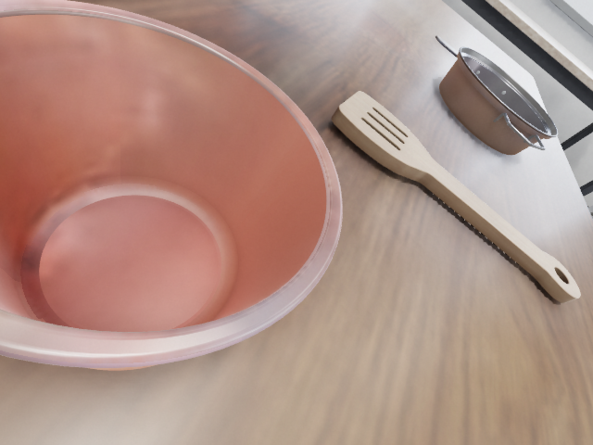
If you measured from the camera, would the spot at pixel (435, 36) or the silver pot near (477, 104) be closer?
The silver pot near (477, 104) is closer.

Estimate the distance from the camera to the spot at pixel (394, 22). Roughly is fine.
About 31 centimeters.

Which of the spot at pixel (139, 407) and the slotted wooden utensil near (380, 141) is the camera farther from?
It would be the slotted wooden utensil near (380, 141).

If I'm looking through this camera, how far away is the spot at pixel (495, 233)? Roughly is fine.
About 15 centimeters.

distance camera the spot at pixel (170, 371)
Roughly is fine.
Around 7 centimeters.

Estimate the camera's range to the spot at pixel (379, 366). Roughly is fine.
The spot at pixel (379, 366) sits about 9 centimeters away.

i need the depth for the spot at pixel (327, 70)
Roughly is fine.
Its depth is about 18 centimeters.

